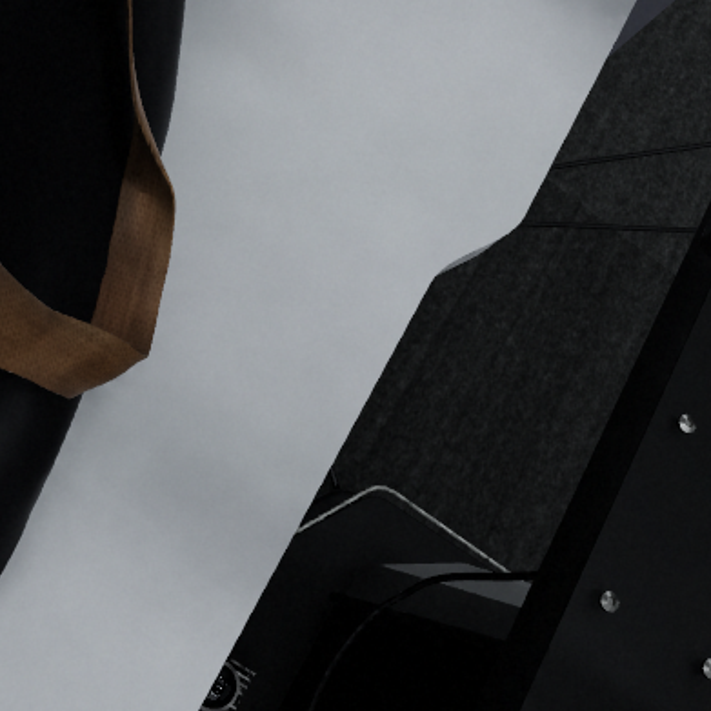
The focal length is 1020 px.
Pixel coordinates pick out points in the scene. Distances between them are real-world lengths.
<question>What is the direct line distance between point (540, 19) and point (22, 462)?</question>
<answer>0.36 m</answer>
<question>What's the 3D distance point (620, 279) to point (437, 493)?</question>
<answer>0.42 m</answer>
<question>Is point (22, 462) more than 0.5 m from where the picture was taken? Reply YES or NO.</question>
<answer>NO</answer>
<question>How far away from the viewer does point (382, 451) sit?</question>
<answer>1.27 m</answer>
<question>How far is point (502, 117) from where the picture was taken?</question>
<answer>0.52 m</answer>
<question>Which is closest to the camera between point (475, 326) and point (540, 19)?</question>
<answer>Point (540, 19)</answer>
